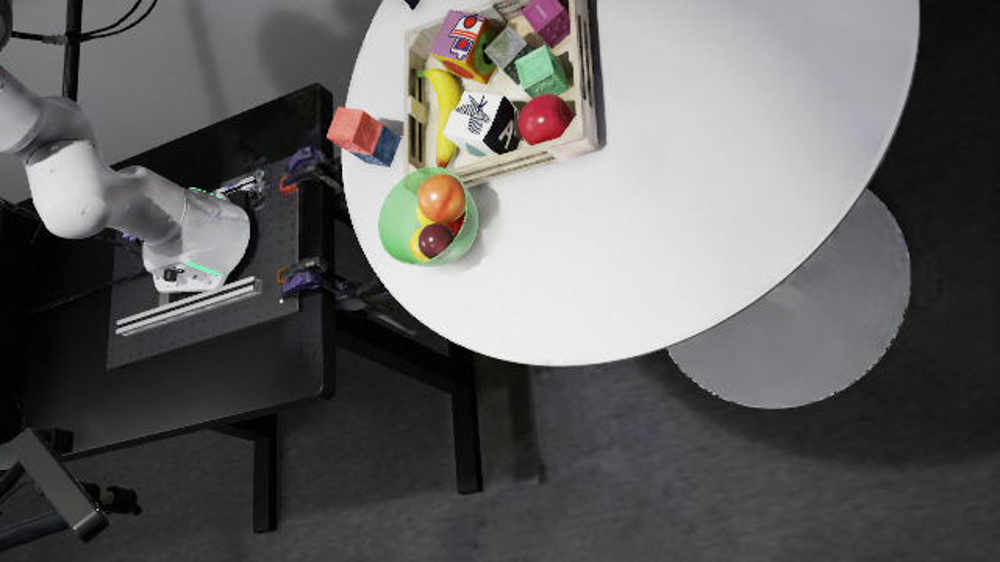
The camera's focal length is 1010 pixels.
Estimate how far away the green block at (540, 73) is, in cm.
151.5
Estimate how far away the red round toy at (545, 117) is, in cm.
142.5
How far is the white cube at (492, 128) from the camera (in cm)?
150.1
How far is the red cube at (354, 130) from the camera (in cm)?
156.7
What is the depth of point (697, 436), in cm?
234.8
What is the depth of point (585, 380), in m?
2.532
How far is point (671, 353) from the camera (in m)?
2.429
